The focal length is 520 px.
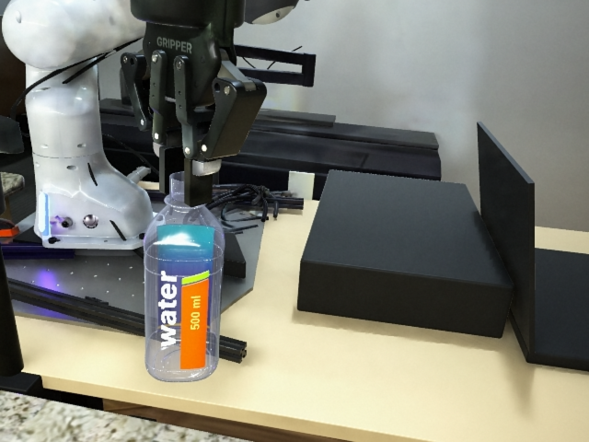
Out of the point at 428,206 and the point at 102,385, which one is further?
the point at 428,206

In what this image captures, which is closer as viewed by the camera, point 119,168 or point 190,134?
point 190,134

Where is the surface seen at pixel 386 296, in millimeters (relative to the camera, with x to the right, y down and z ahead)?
(133, 109, 750)

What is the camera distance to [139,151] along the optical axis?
200.9cm

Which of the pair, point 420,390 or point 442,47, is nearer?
point 420,390

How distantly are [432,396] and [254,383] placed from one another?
0.704 ft

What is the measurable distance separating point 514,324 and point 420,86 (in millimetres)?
1595

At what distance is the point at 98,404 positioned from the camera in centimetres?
116.9

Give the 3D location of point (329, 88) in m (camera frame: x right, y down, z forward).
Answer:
(0.148, -0.567, 2.237)

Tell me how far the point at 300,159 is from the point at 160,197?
89.1cm

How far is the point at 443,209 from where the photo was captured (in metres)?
0.97

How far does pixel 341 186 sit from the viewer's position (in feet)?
3.48

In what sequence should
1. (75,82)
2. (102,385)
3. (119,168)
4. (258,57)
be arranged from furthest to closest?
(119,168), (258,57), (75,82), (102,385)

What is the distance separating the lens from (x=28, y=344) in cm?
67.0

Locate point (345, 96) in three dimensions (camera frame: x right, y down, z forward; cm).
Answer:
(21.9, -53.6, 223.8)

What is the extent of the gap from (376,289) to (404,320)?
65 mm

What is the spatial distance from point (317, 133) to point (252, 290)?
1.34m

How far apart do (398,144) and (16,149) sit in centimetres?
173.5

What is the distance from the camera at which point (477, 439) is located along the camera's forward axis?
22.38 inches

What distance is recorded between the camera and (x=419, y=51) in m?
2.12

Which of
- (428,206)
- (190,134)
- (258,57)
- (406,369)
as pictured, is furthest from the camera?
(258,57)

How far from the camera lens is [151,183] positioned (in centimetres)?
125.2

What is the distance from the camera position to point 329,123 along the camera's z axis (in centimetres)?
213.0
